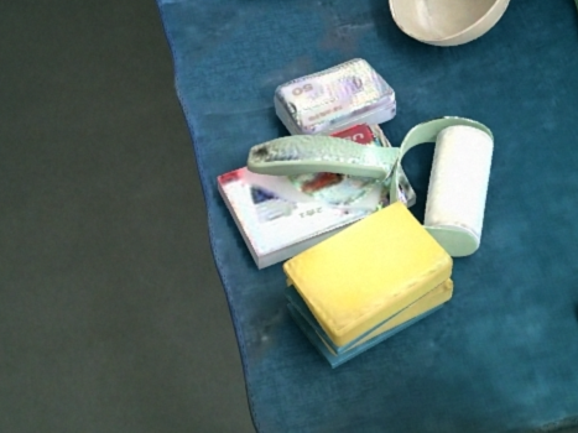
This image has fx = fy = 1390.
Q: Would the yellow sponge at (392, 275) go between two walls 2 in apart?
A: no
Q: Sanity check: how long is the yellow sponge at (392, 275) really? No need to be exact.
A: approx. 4 in
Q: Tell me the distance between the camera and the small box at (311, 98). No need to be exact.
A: approx. 45 in
